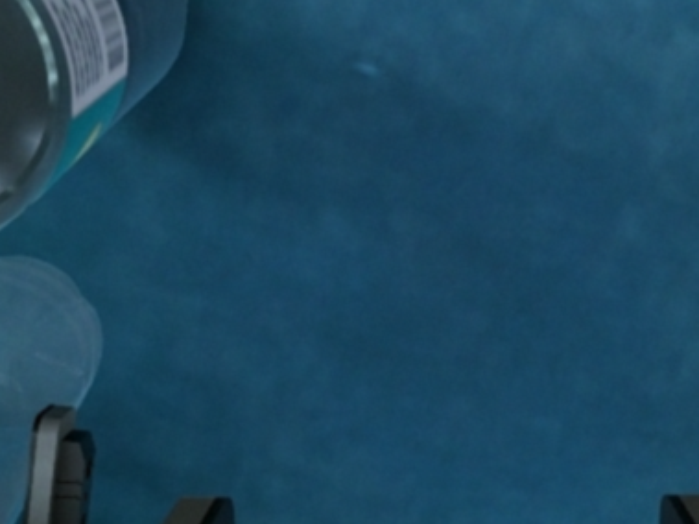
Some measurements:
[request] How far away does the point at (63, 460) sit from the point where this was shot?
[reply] 29.1 centimetres
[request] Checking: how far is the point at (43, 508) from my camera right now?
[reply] 28.8 centimetres
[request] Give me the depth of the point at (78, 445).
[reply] 29.1 centimetres
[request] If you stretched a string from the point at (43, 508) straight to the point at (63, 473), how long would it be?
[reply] 1.0 centimetres
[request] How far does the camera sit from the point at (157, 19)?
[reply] 27.3 centimetres
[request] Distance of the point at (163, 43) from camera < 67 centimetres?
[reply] Yes
